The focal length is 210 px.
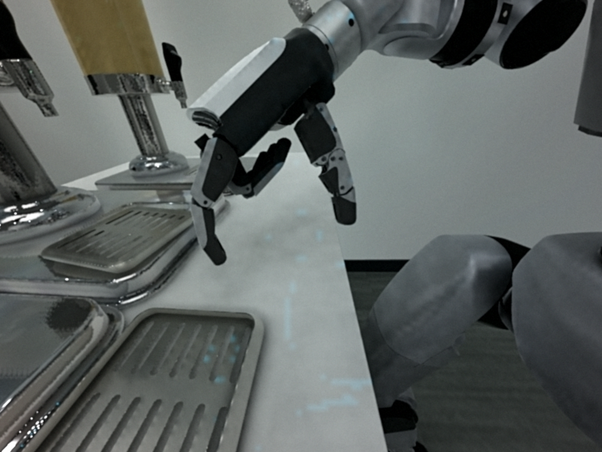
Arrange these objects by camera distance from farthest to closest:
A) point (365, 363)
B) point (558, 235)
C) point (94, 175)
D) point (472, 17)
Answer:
point (94, 175), point (472, 17), point (558, 235), point (365, 363)

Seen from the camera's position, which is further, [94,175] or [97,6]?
[94,175]

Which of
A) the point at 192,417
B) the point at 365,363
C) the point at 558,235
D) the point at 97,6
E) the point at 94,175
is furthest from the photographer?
the point at 94,175

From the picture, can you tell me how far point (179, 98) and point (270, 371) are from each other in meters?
0.46

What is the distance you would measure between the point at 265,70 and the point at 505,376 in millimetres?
1135

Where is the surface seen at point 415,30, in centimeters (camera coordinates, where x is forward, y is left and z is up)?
(18.9, -10.4, 18.1)

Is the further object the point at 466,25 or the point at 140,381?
the point at 466,25

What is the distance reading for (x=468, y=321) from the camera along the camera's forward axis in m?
0.23

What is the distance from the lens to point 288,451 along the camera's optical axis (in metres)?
0.10

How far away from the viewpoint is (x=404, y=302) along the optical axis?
26.7 cm

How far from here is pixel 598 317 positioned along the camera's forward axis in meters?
0.12

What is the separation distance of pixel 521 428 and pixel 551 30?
97.2cm

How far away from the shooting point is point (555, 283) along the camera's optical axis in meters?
0.14

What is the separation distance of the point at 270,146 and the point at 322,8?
0.12 metres

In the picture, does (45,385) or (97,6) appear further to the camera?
(97,6)

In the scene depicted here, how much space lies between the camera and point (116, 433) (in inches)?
4.23

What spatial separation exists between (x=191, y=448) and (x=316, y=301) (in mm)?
107

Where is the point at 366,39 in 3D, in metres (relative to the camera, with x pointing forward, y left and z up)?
(0.175, -0.055, 0.160)

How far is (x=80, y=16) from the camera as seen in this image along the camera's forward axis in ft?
0.94

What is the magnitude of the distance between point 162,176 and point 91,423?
40.2 centimetres

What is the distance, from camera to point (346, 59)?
0.580 ft

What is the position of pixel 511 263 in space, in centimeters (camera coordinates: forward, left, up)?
(21.3, -20.7, -3.6)

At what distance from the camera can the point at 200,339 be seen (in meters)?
0.15
